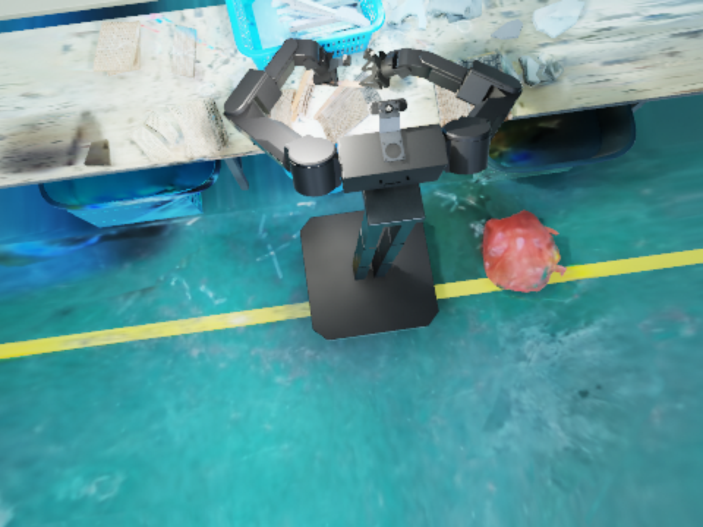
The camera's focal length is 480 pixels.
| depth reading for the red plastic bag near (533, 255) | 2.38 metres. |
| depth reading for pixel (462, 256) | 2.59 metres. |
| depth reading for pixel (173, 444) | 2.37 metres. |
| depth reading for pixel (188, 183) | 2.28 metres. |
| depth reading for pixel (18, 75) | 1.72 metres. |
